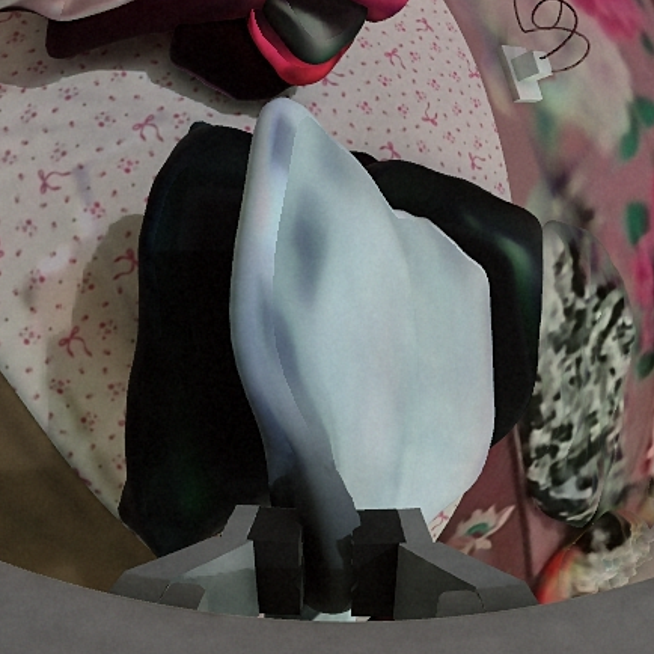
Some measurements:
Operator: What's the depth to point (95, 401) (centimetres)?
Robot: 34.8 cm
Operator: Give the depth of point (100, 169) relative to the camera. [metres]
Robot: 0.334 m
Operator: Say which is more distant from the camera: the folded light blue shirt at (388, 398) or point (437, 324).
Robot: point (437, 324)
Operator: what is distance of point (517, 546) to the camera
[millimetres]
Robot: 711 mm
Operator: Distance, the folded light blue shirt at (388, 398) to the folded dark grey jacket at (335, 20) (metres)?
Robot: 0.318 m
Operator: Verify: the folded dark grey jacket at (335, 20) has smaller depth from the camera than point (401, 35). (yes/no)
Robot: yes
